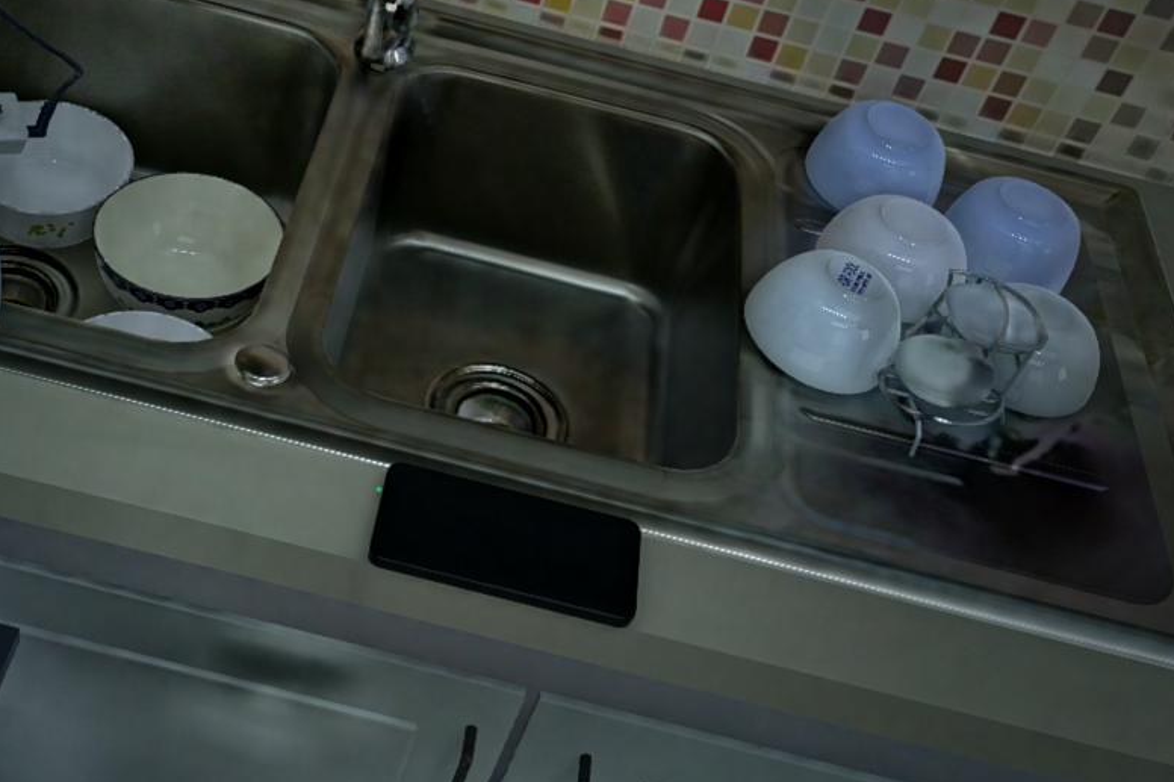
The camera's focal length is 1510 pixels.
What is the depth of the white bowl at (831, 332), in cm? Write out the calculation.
True size ≈ 9.5 cm
Edges: (790, 375), (863, 261)
Size in pixels = √((863 - 790)² + (375 - 261)²) = 135 px
Depth = focal length · true size / size in pixels = 1510 · 9.5 / 135 = 106.3 cm
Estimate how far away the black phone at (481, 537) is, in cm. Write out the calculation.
True size ≈ 15.4 cm
Edges: (376, 511), (638, 577)
Size in pixels = √((638 - 376)² + (577 - 511)²) = 270 px
Depth = focal length · true size / size in pixels = 1510 · 15.4 / 270 = 86.1 cm
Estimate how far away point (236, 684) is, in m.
0.97
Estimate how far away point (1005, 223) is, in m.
1.13
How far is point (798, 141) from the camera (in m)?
1.24
